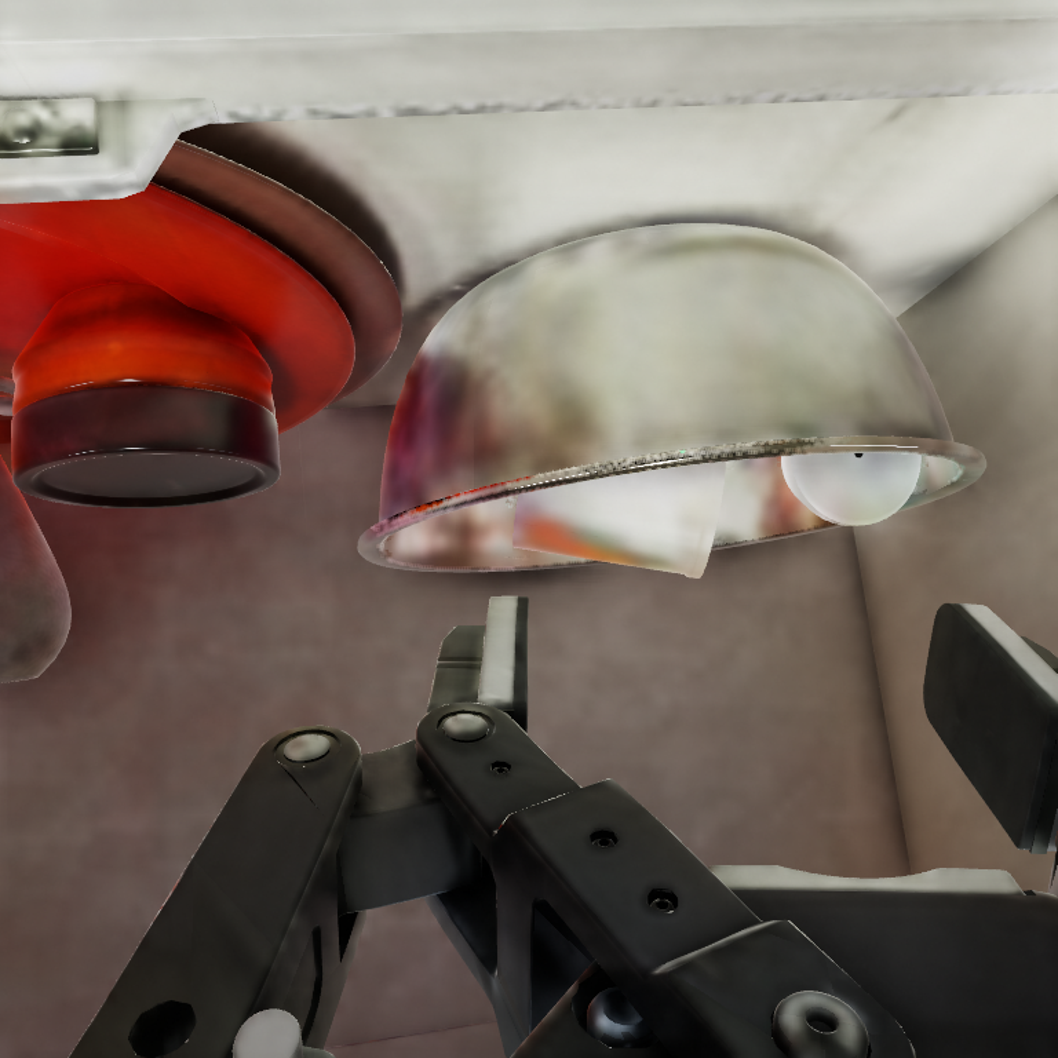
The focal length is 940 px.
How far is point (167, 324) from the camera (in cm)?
23.1
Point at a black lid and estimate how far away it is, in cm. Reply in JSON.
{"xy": [65, 444], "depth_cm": 22.1}
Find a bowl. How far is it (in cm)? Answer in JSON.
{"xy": [498, 411], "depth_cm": 22.5}
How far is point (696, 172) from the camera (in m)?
0.23
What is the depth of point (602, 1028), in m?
0.08
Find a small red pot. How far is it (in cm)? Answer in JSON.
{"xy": [156, 346], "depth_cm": 22.8}
